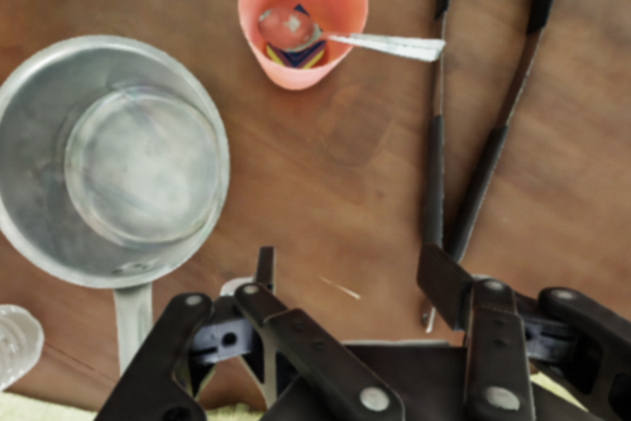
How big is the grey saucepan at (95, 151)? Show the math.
True size: about 15.5 cm
Opposite edges: (22, 62), (185, 260)
Size in pixels = sqrt((185 - 22)^2 + (260 - 62)^2) = 256 px
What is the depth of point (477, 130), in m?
0.296
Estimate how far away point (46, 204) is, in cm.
25.9
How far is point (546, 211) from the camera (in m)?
0.301
